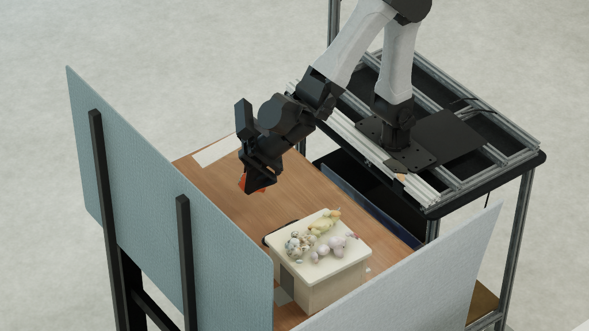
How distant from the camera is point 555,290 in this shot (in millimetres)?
3209

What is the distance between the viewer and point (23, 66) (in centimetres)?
393.5

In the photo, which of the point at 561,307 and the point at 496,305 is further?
the point at 561,307

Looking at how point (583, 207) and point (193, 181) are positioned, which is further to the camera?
point (583, 207)

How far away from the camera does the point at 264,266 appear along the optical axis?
199.5cm

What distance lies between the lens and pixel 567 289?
321.1 cm

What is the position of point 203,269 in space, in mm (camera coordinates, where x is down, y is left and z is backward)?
(192, 168, -2216)

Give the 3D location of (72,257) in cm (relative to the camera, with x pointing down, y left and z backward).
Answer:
(25.2, 60.6, -328.0)

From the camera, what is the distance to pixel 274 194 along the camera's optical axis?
250.4 centimetres

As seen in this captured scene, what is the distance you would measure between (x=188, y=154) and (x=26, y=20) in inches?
68.90

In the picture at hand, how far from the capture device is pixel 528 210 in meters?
3.444

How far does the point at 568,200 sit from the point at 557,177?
3.88 inches

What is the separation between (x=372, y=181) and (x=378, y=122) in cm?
23.4

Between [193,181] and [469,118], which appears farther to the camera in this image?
[469,118]

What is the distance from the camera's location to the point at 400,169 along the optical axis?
8.242 feet

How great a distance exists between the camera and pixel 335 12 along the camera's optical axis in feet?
8.576

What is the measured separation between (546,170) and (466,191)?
3.694 feet
